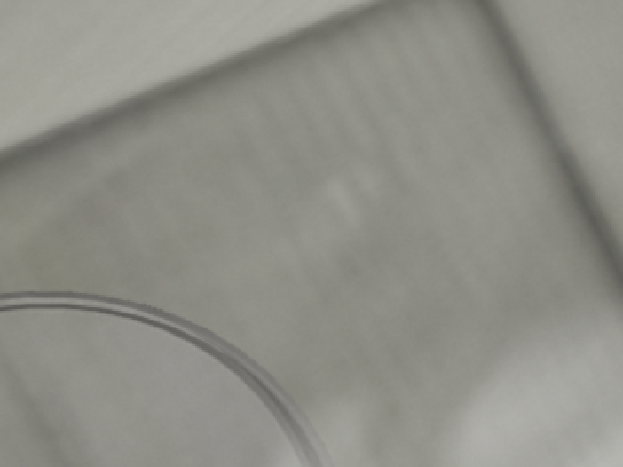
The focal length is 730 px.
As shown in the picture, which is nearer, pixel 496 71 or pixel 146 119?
pixel 146 119

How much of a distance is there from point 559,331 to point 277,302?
0.162ft

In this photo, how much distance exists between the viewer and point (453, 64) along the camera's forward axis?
0.120m

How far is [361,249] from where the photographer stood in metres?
0.110

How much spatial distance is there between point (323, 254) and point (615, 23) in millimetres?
54

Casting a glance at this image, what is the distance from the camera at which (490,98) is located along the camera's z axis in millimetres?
122

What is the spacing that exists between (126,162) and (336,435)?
1.88 inches

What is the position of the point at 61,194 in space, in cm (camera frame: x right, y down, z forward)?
(-3.2, -0.5, 9.7)

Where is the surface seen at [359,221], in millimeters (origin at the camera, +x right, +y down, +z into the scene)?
(7, -2, 111)

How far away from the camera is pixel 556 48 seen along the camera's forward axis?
0.378 ft

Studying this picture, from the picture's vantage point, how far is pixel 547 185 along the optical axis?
4.86 inches

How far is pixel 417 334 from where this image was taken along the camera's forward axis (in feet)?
0.366

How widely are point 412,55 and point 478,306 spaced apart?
0.042 m

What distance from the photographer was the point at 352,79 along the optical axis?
11.3cm

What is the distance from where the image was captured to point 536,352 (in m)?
0.118

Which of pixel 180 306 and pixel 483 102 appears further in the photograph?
pixel 483 102

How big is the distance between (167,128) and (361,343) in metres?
0.041

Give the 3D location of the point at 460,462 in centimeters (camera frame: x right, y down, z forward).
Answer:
(2.3, 3.5, 11.1)

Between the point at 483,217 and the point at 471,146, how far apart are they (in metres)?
0.012

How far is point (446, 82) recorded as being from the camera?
0.391ft
